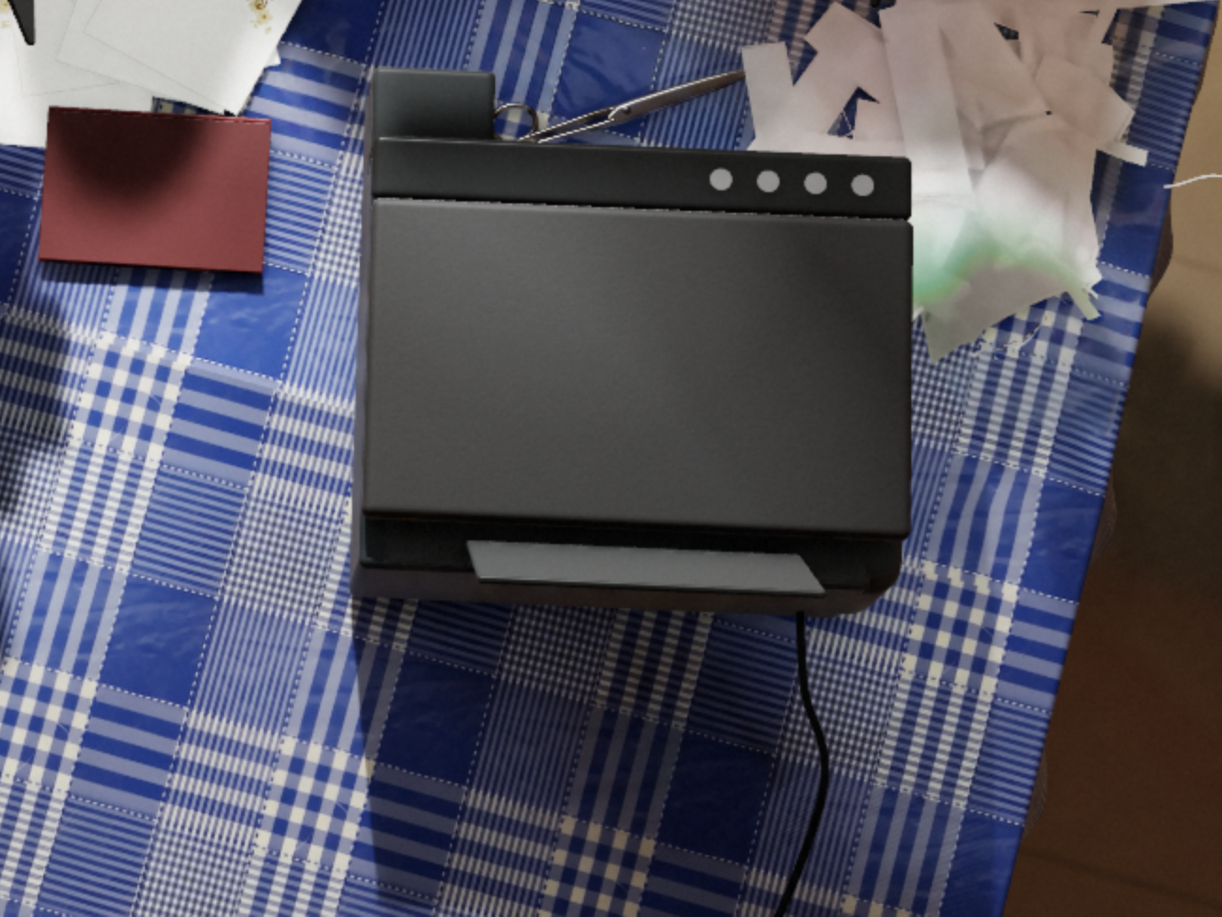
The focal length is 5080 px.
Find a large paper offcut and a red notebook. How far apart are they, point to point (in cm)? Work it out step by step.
Large paper offcut: pixel (929, 166), depth ≈ 339.0 cm
Red notebook: pixel (108, 202), depth ≈ 339.7 cm
Offset in the image plane ≈ 54.8 cm
Depth offset = 339.7 − 339.0 = 0.7 cm
Straight-line distance = √(offset in the image plane² + depth offset²) = √(54.8² + 0.7²) = 54.8 cm
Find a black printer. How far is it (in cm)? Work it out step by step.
Position in the image: (680, 302)
Edge pixels: (358, 331), (911, 354)
Size in the image = √((911 − 358)² + (354 − 331)²) = 553 px
True size ≈ 34.9 cm
Depth = focal length × true size ÷ size in the image = 5080 × 34.9 ÷ 553 = 320.6 cm
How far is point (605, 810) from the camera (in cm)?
331.7
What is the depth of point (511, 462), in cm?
319.3
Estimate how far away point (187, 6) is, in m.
3.43
